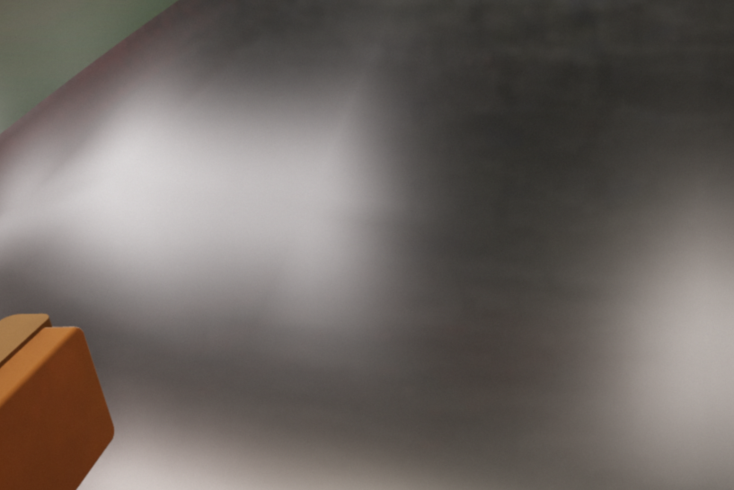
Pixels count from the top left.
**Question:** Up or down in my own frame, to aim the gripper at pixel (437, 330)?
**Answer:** down

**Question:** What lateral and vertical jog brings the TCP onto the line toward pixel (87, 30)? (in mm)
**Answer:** left: 94, up: 13

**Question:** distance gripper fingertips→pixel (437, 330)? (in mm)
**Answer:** 32

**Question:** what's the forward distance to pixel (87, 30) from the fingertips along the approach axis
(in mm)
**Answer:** 131

